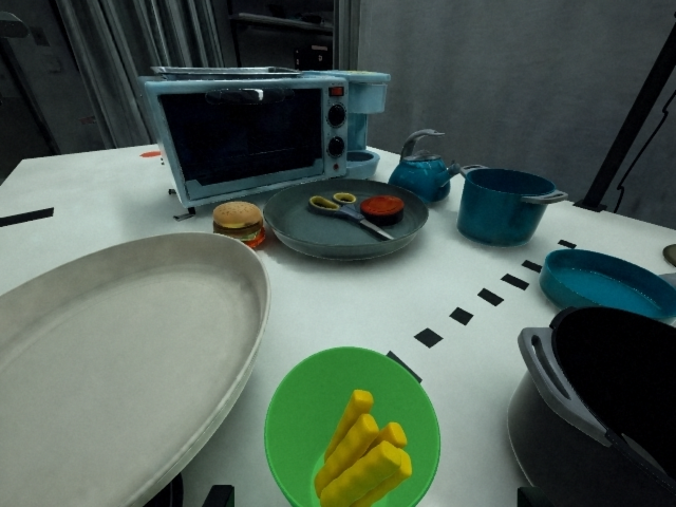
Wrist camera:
Q: In 3D, how far are the fingertips from point 552,350 (inches)? Round it. Format: JSON
A: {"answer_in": 5}
Q: What distance is the teal pot at 504,217 from the camera at (inches)? Round it. Format: JSON
A: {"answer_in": 15}
Q: Compute the lateral displacement of the red patty toy at 376,208 from the center of the fingertips. Give it in inches. Round it. Format: JSON Use signs: + is right.
A: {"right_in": 2}
Q: Range to the scissors at 346,212 (inches)? Round it. Format: JSON
A: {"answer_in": 18}
Q: Quick one: depth of the yellow toy chip at 373,469 (inches)? Round it. Format: JSON
A: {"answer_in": 5}
Q: If I want the jaws centered on the teal pot at 504,217 vertically in the wrist view, how far up or down do I go (inches)? Round it. Format: JSON Use signs: + is down.
A: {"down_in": -5}
Q: What's the sideways correction so the jaws line up with point 14,312 (inches)? Round it. Format: JSON Count right as positive.
A: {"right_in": -11}
Q: i need the depth for the red patty toy at 376,208
Give it in inches. Round it. Format: JSON
A: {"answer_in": 18}
